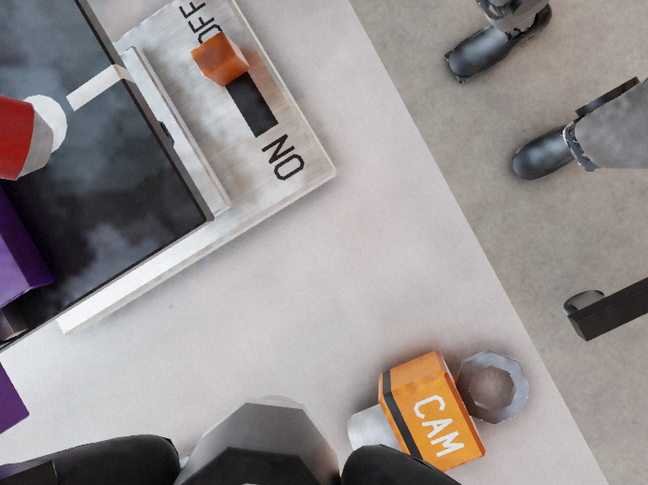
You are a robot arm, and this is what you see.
The camera is separated from the surface at x=201, y=360 by 241 millimeters.
The surface at x=27, y=29 lies at a distance from the surface at x=399, y=11 of about 901 millimeters.
Of the surface at x=430, y=102 and the surface at x=232, y=101, the one farther from the camera is the surface at x=430, y=102.
